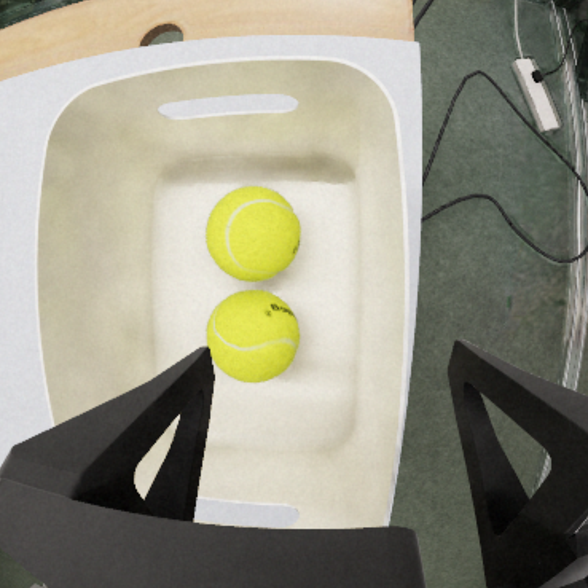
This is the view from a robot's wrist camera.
In this photo, does the white power strip at (540, 115) lie less than 400 mm from the point the shot was taken from? (yes/no) -> No
Roughly how far is point (88, 187) from the white power strip at (540, 115) in the actual scene? -> 1081 mm
Point (78, 48) to point (351, 144), how far? -> 341 mm
How far away from the viewer does point (117, 176) sit? -> 239 mm
Which is the closer of the two, point (466, 485) or point (88, 187)? -> Point (88, 187)
